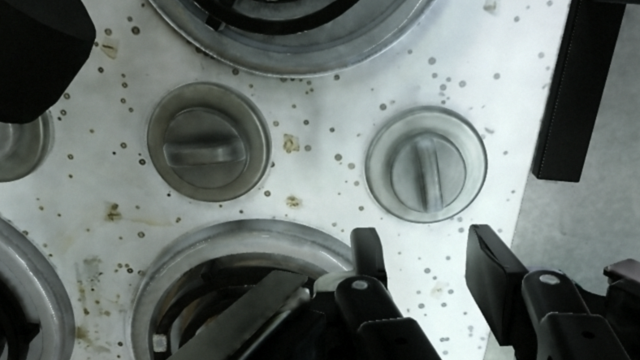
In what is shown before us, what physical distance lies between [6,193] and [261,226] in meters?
0.118

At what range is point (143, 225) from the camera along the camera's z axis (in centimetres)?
24.5

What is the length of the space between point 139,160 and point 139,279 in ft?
0.202

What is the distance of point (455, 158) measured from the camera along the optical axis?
0.214 meters

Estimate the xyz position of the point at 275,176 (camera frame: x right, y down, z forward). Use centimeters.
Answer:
(-2.0, -0.1, 23.3)

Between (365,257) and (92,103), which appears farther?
(92,103)

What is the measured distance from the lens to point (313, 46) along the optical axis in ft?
0.672

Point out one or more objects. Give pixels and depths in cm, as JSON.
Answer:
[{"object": "hob knob", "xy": [425, 172], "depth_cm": 20.7}]

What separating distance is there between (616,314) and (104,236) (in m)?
0.216

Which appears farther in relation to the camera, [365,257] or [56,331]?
[56,331]

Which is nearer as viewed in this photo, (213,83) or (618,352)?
(618,352)

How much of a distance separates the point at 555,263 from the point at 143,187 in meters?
0.812

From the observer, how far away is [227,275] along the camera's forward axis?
9.11 inches

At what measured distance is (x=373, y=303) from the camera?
0.114 meters

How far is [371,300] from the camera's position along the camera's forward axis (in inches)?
4.56

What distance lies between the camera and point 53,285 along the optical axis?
254mm

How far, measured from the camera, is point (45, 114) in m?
0.227

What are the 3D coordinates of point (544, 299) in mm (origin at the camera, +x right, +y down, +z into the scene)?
(50, 27, 113)
